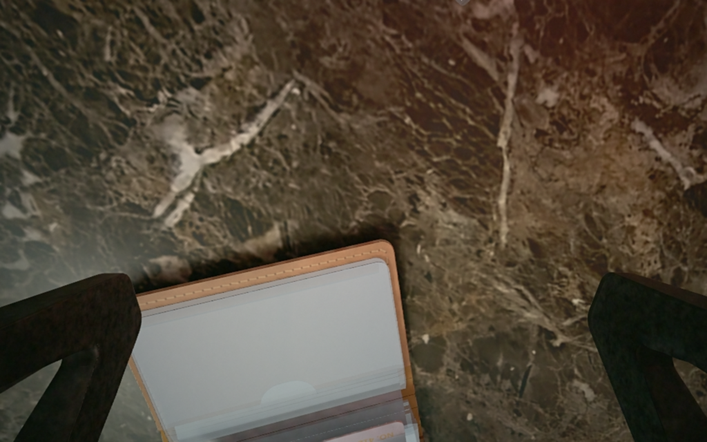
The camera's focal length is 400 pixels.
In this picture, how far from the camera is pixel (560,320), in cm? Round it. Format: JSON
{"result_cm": 18}
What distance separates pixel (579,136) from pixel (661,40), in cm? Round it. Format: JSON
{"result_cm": 5}
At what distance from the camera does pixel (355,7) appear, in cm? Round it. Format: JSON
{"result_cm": 14}
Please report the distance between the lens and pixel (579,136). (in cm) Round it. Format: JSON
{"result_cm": 16}
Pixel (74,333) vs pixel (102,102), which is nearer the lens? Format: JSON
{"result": "pixel (74,333)"}
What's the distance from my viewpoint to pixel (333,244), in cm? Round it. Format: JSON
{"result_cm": 16}
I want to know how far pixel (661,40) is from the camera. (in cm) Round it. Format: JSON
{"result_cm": 16}
